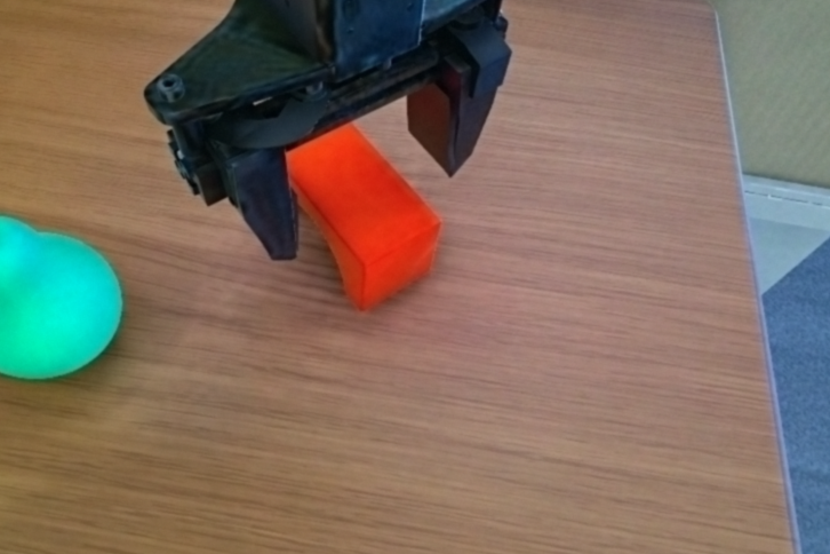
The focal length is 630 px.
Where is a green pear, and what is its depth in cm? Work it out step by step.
Pixel: (42, 330)
Opposite edges: (4, 373), (49, 233)
Span in the image = √((49 − 4)² + (373 − 233)²) = 147 px
Real span ≈ 3.8 cm
Distance from the camera = focal length × real span / span in the image = 630 × 3.8 / 147 = 16.3 cm
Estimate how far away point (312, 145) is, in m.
0.20
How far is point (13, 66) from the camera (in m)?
0.25
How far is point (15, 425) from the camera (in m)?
0.18
